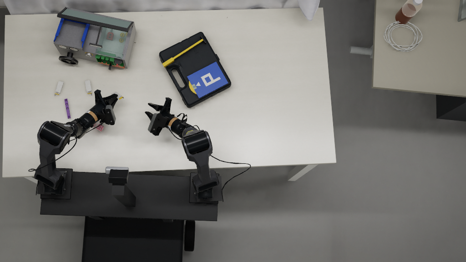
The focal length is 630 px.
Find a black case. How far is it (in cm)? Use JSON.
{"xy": [191, 57], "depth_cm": 266.8}
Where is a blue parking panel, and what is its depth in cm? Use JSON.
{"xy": [214, 76], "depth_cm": 265.3}
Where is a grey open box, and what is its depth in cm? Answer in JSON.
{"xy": [81, 40], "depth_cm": 255.0}
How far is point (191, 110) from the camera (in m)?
2.684
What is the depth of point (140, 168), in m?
2.621
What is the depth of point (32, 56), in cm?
268.2
